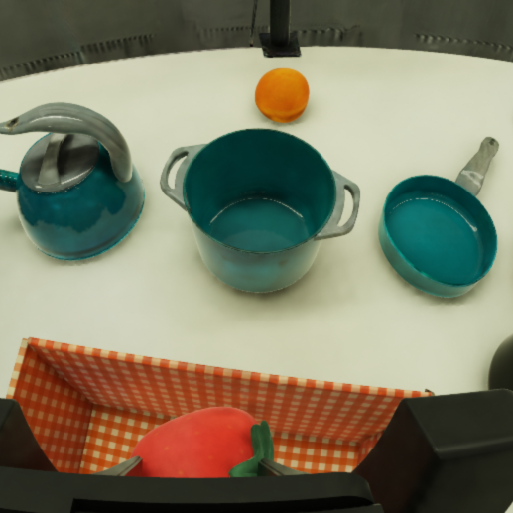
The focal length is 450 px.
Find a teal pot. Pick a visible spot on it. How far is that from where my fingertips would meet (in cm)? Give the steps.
Where the fingertips would meet: at (196, 465), depth ≈ 15.5 cm
Teal pot: at (279, 215), depth ≈ 40.1 cm
Ahead = object depth − fingertip depth = 40.1 − 15.5 = 24.6 cm
Right of the fingertips ≈ 7.4 cm
Down from the fingertips ≈ -13.2 cm
Distance = √(ahead² + right² + down²) = √(24.6² + 7.4² + (-13.2)²) = 28.9 cm
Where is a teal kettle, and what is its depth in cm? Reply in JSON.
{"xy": [115, 198], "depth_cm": 37.6}
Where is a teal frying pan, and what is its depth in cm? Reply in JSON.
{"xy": [418, 241], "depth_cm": 37.7}
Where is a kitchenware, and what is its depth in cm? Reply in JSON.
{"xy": [41, 173], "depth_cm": 34.6}
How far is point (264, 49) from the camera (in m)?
0.492
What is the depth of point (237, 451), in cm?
13.8
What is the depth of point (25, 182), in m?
0.356
